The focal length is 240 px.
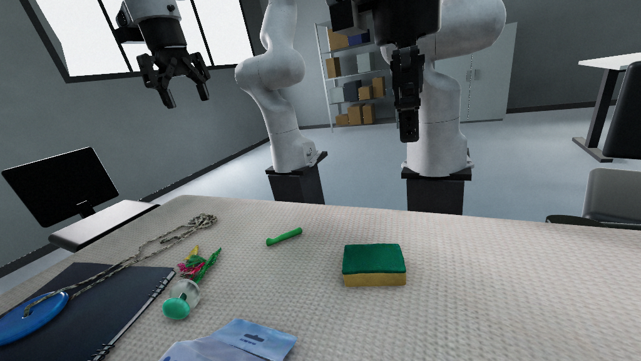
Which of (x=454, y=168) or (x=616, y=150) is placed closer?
(x=454, y=168)

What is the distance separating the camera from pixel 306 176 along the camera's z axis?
2.933 feet

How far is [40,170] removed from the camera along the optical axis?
4.431 ft

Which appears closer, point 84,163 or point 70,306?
point 70,306

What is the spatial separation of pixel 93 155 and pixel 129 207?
15.88 inches

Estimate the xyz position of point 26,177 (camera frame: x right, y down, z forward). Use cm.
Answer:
(-158.6, -1.9, 130.7)

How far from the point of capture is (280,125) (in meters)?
0.816

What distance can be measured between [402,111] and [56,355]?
0.584m

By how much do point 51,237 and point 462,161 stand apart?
2042 millimetres

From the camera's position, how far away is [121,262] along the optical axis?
0.525 m

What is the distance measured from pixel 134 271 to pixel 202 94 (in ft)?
1.366

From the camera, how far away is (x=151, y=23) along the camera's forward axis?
0.459 metres

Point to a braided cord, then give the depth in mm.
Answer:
(207, 220), 641 mm

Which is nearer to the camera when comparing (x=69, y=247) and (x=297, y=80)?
(x=297, y=80)

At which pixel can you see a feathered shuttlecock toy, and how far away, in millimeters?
[179,304], 368 millimeters

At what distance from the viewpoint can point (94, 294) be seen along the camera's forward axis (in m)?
0.457

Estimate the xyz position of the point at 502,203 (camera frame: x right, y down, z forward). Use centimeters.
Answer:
(129.3, 16.2, 172.2)

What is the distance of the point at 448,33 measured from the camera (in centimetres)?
51.1

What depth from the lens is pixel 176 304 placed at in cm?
36.8

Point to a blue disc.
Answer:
(18, 327)
